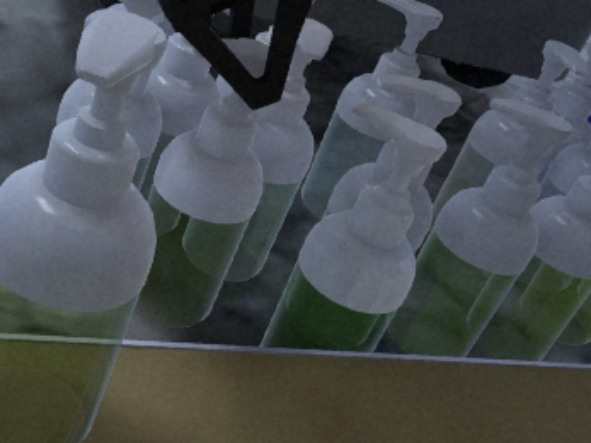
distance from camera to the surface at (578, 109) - 25.7 inches
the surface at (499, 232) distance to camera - 19.1 inches
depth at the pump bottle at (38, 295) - 10.2 inches
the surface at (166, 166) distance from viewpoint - 17.0 inches
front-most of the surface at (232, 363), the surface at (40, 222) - the surface at (40, 222)
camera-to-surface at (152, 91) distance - 19.0 inches
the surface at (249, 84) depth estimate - 15.6 inches
